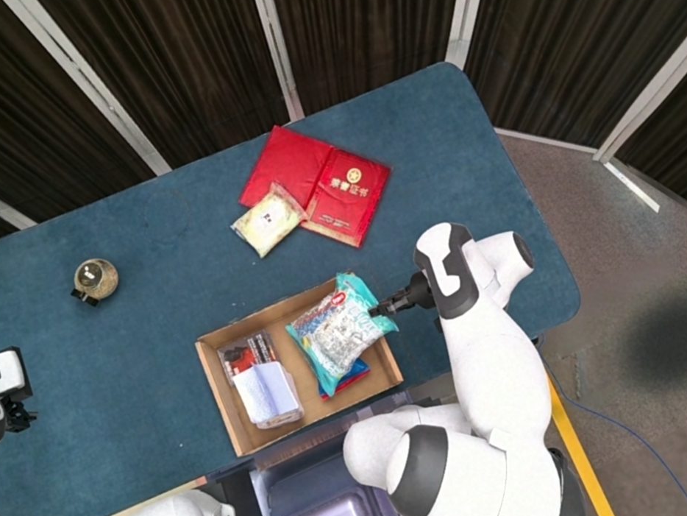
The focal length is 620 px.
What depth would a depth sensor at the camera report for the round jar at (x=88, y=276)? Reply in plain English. Roughly 1.41 m from the viewpoint.
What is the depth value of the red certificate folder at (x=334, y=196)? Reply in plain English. Roughly 1.49 m.
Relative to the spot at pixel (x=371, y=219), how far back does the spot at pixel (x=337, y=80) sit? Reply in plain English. My estimate is 0.55 m.
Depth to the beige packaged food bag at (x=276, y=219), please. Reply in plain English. 1.46 m or so.
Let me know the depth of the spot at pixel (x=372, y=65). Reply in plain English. Maybe 1.94 m.
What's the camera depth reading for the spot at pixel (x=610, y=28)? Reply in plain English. About 1.59 m from the camera.
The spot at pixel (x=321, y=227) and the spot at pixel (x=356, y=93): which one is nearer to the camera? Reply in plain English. The spot at pixel (x=321, y=227) is the nearer one.
